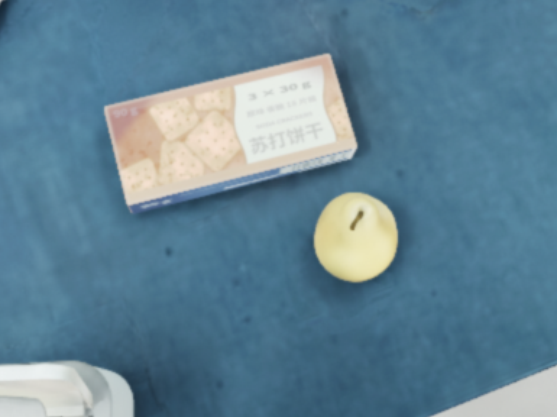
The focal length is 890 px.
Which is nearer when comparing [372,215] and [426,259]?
[372,215]

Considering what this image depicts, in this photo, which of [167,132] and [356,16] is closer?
[167,132]

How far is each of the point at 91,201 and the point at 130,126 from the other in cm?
7.8

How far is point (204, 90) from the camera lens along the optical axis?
2.505 ft

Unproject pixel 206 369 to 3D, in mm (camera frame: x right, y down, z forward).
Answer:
(-61, 136, 757)

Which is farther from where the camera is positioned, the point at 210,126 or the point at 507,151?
the point at 507,151

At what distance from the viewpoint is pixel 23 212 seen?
0.775 meters

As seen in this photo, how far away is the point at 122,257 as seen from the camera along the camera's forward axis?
771 millimetres

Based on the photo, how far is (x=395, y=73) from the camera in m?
0.818

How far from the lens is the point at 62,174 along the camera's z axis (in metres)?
0.783

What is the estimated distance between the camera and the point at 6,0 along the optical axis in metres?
0.811

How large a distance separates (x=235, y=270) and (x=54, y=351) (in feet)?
0.538

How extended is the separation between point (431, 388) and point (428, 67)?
29.3 centimetres

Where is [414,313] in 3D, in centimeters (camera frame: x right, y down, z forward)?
(11.9, 9.2, 77.5)

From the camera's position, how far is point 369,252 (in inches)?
28.32

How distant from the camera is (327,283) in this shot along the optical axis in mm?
776

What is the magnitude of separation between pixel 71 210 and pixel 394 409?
32.5 cm
